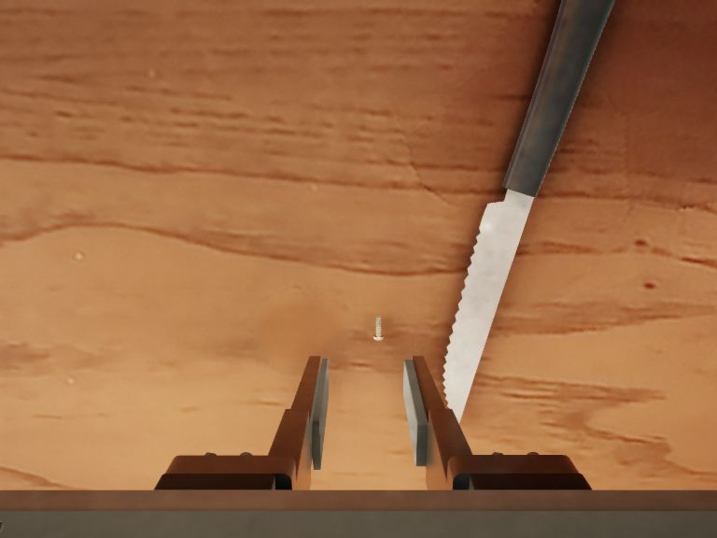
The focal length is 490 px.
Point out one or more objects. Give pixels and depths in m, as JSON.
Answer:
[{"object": "black handled knife", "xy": [567, 36], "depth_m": 0.161}]

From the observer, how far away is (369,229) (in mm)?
187

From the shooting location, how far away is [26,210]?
0.185 metres

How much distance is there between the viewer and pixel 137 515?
0.285 feet

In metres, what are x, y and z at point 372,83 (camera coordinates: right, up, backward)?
(0.005, 0.065, -0.173)

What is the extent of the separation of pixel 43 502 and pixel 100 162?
12.7cm

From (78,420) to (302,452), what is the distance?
13.9 centimetres

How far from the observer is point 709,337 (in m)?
0.200

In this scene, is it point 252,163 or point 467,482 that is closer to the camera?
point 467,482

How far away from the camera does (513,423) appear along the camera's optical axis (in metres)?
0.210

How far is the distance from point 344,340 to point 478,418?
0.067 metres

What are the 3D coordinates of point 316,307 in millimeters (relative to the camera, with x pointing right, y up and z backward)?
(-16, -15, -196)

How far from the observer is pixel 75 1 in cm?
16.6

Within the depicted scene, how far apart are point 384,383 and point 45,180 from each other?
0.151 m

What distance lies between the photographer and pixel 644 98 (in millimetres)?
175

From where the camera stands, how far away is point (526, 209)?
0.181 meters

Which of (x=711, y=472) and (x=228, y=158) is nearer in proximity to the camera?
(x=228, y=158)
